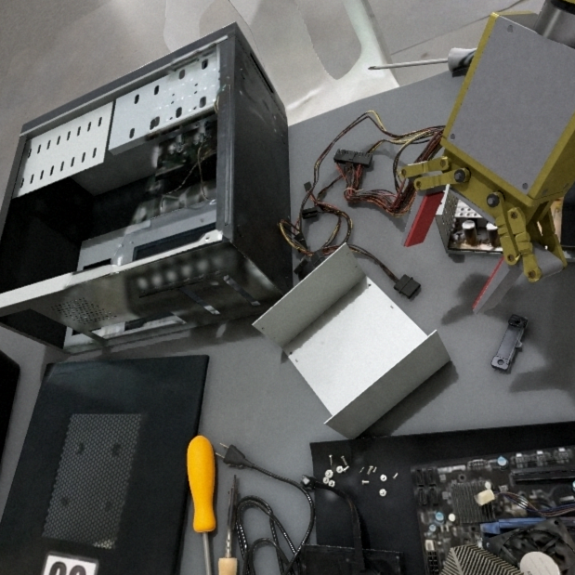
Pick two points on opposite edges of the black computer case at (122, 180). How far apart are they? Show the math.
Actual size ≈ 38.0 cm
Edge pixels: (102, 86), (155, 335)
Apparent size = √((155 − 102)² + (335 − 86)²) = 255 px
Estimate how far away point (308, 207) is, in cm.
72.7
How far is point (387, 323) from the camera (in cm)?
60.3
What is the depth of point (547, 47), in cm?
31.3
